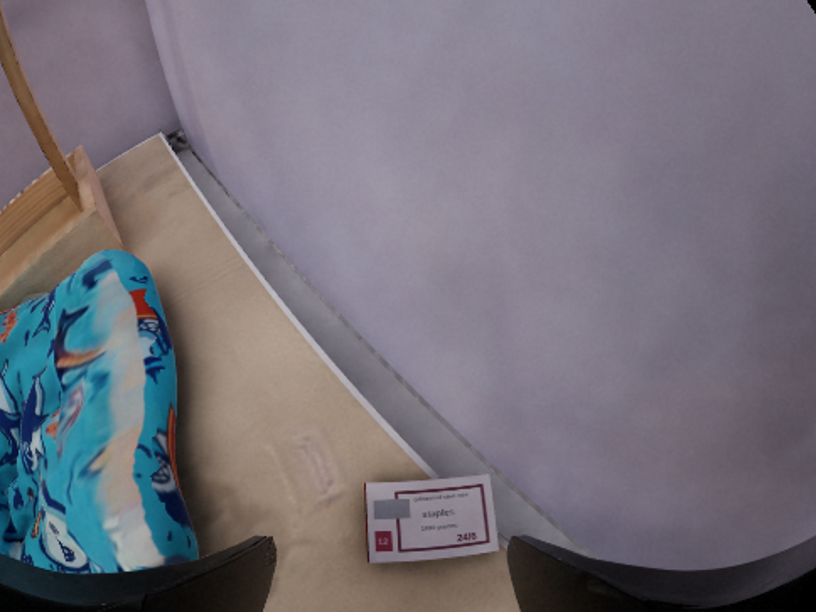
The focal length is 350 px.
Question: How far should you strafe to line up with the point at (609,366)? A rough figure will do. Use a full sentence.
Answer: The left/right gap between the gripper fingers and the point at (609,366) measures 6 centimetres to the right.

Question: How far forward until the jaws are level with the point at (280,383)? A rough figure will do. Use a full sentence.
Answer: The forward distance from the fingertips along the tool axis to the point at (280,383) is 10 centimetres.

Question: From the camera, how far is the point at (609,366)? A rough figure will do. Use a full sentence.
Answer: The depth of the point at (609,366) is 8 centimetres.

Question: What lateral offset separates the point at (317,98) from the gripper's fingertips? A rough figure will do. Use a full sentence.
Answer: In the left-right direction, the point at (317,98) is displaced from the claw by 3 centimetres to the left.

Question: My fingers vs the point at (280,383): how far apart, left to right? A rough figure will do. Use a full sentence.
Answer: The arm's lateral step to align the jaws with the point at (280,383) is 6 centimetres to the left.

Question: Measure how far the point at (317,98) sits above or below the gripper's centerline in the wrist view. A rough figure will do. Use a full sentence.
Answer: The up/down offset of the point at (317,98) from the tool axis, in the gripper's frame, is 14 centimetres up.

Question: Tell me the along-axis distance from the gripper's tips to the point at (317,98). A rough figure will do. Use a full sentence.
Answer: Along the tool axis, the point at (317,98) sits beyond the tool tip by 8 centimetres.

